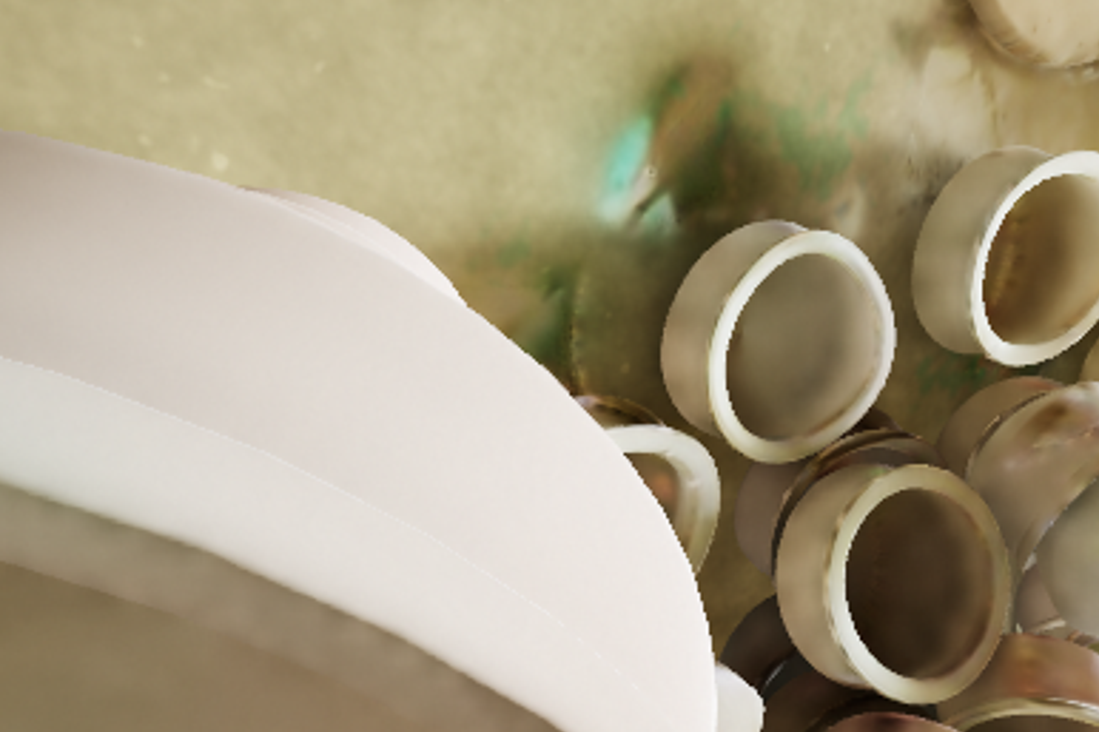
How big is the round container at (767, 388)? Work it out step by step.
Real size: about 12.3 cm
Edge pixels: (721, 438), (840, 236)
Size in pixels = sqrt((840 - 721)^2 + (438 - 236)^2) = 234 px
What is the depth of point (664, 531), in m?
0.08
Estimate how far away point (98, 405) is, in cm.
3.5
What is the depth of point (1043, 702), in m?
0.38
